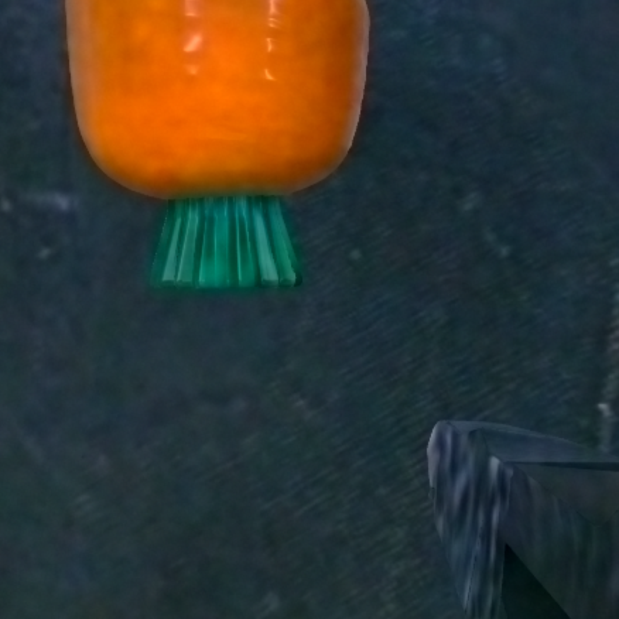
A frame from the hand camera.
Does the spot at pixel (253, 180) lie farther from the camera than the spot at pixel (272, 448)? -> No.
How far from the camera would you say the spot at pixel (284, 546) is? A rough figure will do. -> Its depth is about 29 centimetres.
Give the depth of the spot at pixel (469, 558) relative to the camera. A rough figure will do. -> Roughly 16 centimetres.
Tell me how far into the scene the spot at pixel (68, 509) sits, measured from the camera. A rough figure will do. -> Close to 28 centimetres.
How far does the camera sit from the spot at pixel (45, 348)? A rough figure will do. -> It's about 28 centimetres away.
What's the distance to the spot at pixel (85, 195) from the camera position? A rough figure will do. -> The spot at pixel (85, 195) sits about 28 centimetres away.
